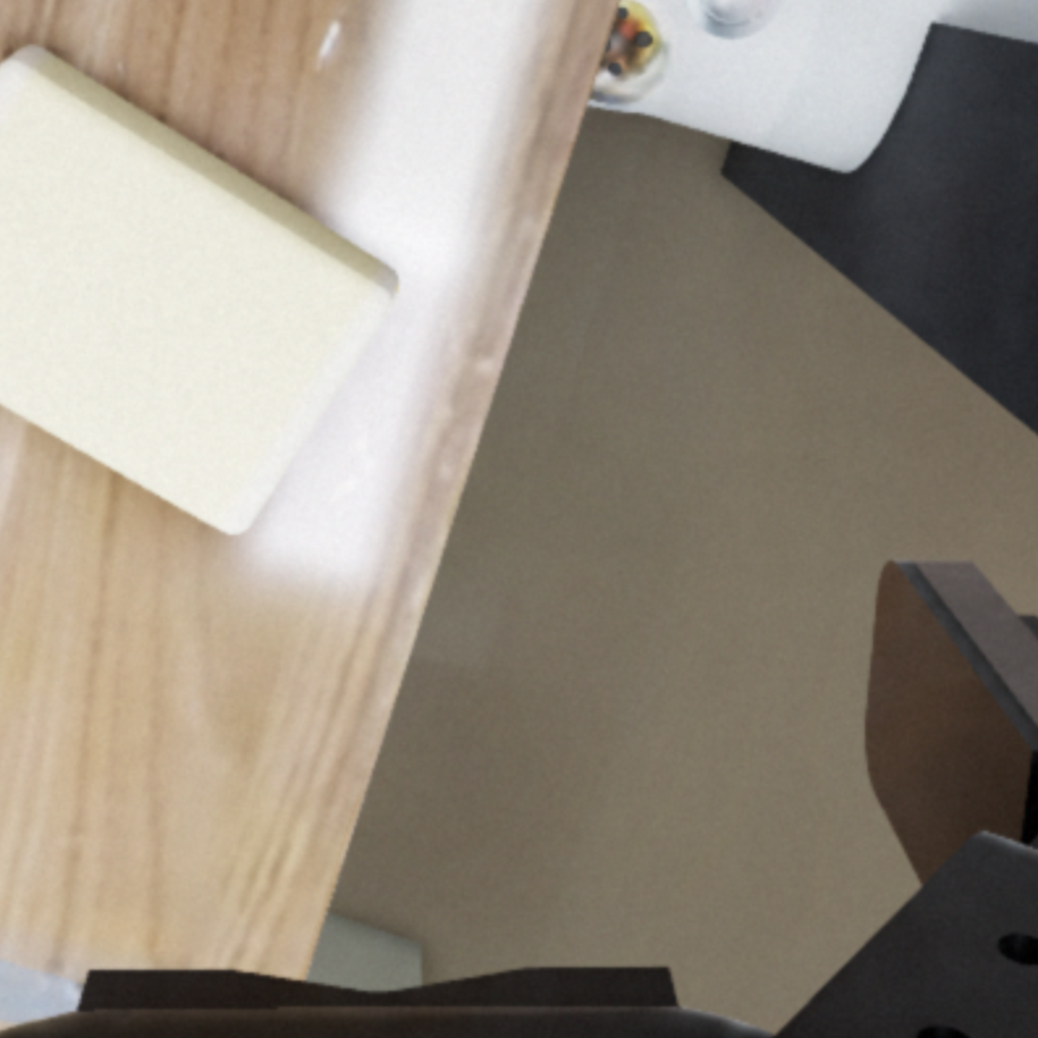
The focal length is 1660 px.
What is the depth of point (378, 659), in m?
0.432
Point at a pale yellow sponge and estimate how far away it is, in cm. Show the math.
Location: (192, 373)
Edges: (42, 429), (214, 156)
Span in pixels = sqrt((214 - 42)**2 + (429 - 156)**2) = 323 px
Actual span ~ 7.6 cm
Distance from the camera = focal length * actual span / span in pixels = 1660 * 7.6 / 323 = 39.1 cm
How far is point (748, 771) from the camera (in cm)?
142.3
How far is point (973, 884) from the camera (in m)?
0.084
